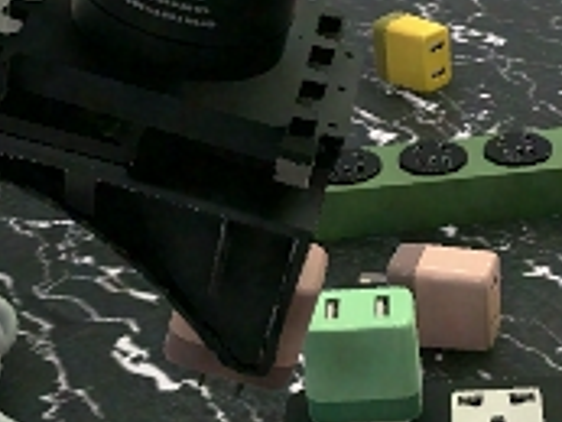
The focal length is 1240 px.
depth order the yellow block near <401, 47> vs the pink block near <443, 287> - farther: yellow block
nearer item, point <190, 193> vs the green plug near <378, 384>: point <190, 193>
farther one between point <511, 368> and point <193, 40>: point <511, 368>
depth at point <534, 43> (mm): 831
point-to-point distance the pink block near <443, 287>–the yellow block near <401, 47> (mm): 285
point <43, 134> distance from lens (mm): 321
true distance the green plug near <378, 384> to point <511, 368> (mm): 102
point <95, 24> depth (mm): 321
